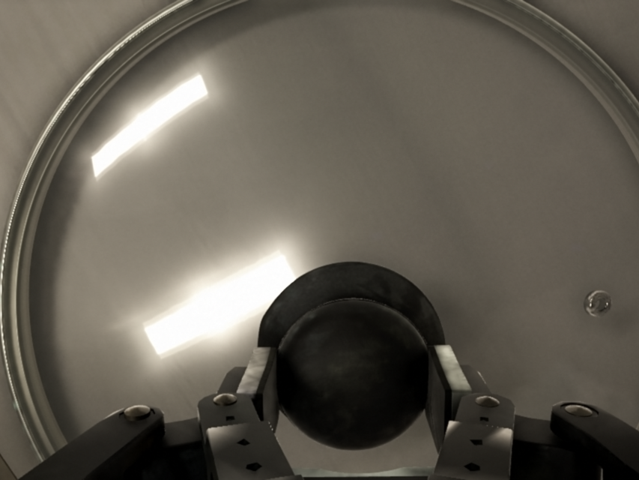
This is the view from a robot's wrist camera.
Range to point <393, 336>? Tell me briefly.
I'd estimate 6.9 in.
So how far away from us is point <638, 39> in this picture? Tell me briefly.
Roughly 8.4 in.
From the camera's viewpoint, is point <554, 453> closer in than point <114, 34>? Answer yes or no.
Yes
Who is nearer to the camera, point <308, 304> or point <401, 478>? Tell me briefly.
The nearer one is point <401, 478>.
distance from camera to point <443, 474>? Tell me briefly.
It's 4.1 in away.
